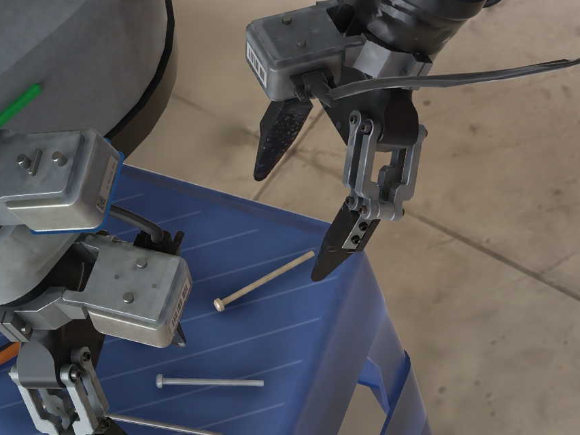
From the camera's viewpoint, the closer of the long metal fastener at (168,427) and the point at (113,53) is the long metal fastener at (168,427).
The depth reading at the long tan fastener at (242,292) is 1.25 m.
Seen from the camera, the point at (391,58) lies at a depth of 1.09 m.
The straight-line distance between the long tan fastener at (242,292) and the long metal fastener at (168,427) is 0.10 m.
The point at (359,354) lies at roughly 1.30 m from the camera.
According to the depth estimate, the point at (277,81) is 1.08 m from the camera.
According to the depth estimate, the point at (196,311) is 1.25 m from the camera.
